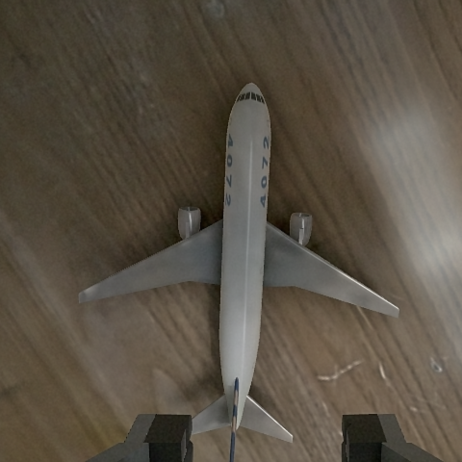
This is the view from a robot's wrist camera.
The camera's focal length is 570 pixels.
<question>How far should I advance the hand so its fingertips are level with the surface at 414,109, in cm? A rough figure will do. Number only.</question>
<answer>8</answer>
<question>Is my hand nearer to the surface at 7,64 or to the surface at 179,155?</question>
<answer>surface at 179,155</answer>
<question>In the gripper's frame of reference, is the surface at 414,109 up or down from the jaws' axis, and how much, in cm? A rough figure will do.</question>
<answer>9 up</answer>
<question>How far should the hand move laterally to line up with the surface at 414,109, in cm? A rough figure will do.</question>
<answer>6 right</answer>
